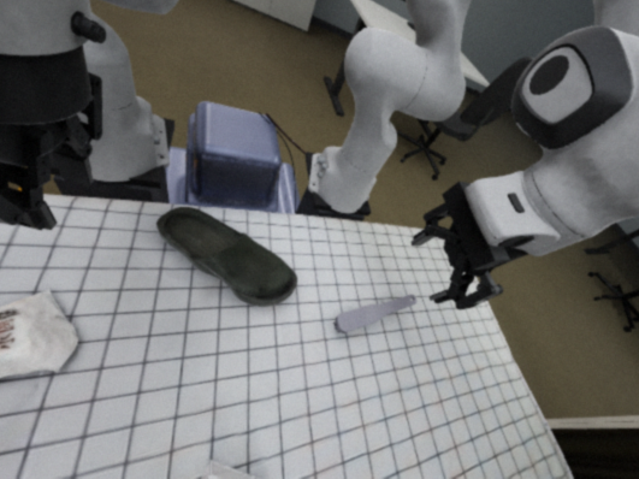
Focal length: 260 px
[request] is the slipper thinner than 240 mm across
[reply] yes
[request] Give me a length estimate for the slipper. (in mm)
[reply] approx. 278 mm
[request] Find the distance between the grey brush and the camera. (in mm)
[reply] approx. 524 mm
